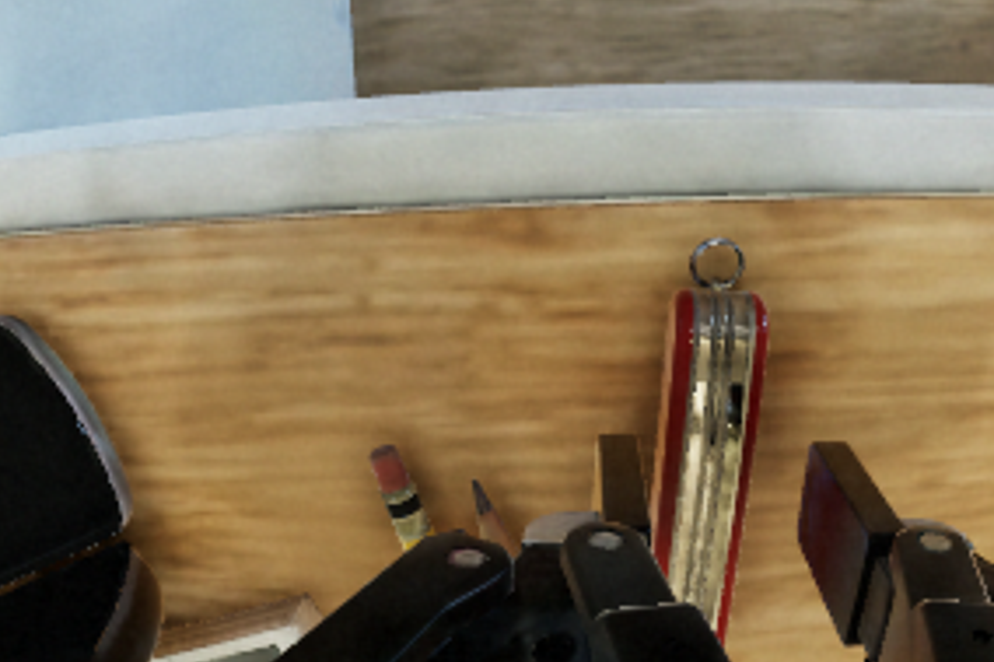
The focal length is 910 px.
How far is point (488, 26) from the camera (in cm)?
87.7
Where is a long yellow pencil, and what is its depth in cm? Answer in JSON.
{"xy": [400, 502], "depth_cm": 18.7}
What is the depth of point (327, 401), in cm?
18.9
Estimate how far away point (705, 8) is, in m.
0.87
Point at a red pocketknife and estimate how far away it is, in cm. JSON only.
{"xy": [719, 376], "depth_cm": 16.6}
